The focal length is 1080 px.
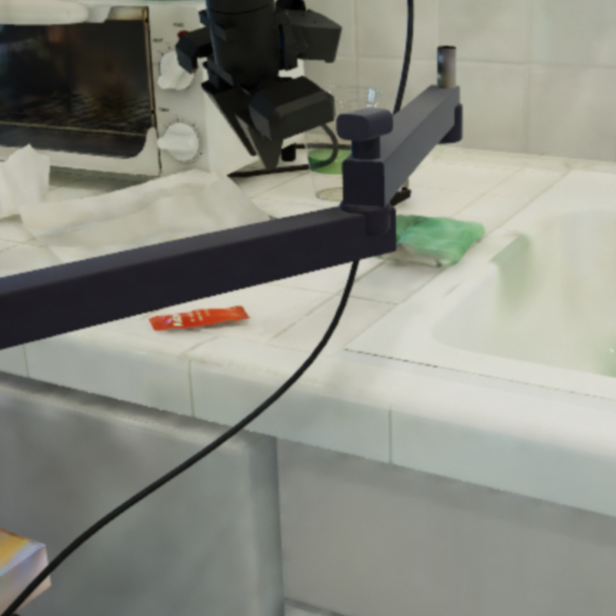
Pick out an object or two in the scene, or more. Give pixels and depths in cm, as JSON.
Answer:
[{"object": "green sponge", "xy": [456, 237], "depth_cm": 96.0}]

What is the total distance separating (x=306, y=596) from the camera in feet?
2.660

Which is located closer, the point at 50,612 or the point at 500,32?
the point at 50,612

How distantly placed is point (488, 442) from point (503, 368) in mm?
77

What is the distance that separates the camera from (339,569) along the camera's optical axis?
2.577ft

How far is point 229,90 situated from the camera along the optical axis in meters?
0.952

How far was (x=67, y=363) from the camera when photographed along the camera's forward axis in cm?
82.6

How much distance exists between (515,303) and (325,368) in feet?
0.991

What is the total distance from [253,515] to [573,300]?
480 mm

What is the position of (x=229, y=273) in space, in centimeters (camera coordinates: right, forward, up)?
(-3.7, 51.7, 1.6)

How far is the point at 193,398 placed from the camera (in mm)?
773

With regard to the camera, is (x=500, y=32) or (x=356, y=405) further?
(x=500, y=32)

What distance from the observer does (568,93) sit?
1.200 meters

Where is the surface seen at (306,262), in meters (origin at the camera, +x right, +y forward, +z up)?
(-0.001, 0.541, 0.023)

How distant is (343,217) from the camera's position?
54.7 cm

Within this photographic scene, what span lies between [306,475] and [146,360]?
141 millimetres

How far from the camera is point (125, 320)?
2.722 feet

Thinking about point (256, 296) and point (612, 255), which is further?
point (612, 255)
